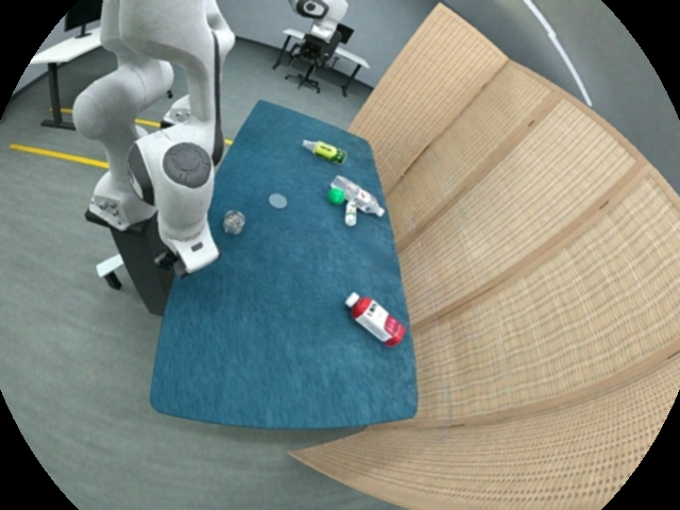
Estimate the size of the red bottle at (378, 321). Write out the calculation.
Real size ~ 16.6 cm
Edge pixels: (355, 302), (400, 341)
Apparent size = sqrt((400 - 355)**2 + (341 - 302)**2) = 60 px
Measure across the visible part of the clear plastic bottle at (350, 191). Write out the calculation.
Real size ~ 21.3 cm
Edge pixels: (333, 180), (379, 210)
Apparent size = sqrt((379 - 333)**2 + (210 - 180)**2) = 55 px
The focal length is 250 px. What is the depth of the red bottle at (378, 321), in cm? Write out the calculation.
Depth = focal length * real size / apparent size = 250 * 16.6 / 60 = 69.2 cm
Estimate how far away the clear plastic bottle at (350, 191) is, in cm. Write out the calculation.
Depth = focal length * real size / apparent size = 250 * 21.3 / 55 = 96.8 cm
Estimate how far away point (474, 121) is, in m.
1.12
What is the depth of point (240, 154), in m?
0.85
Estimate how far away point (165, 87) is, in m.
0.35
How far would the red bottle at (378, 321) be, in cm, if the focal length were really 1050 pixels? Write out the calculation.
Depth = focal length * real size / apparent size = 1050 * 16.6 / 60 = 290.5 cm
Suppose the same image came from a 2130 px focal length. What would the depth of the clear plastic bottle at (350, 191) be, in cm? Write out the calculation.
Depth = focal length * real size / apparent size = 2130 * 21.3 / 55 = 824.9 cm
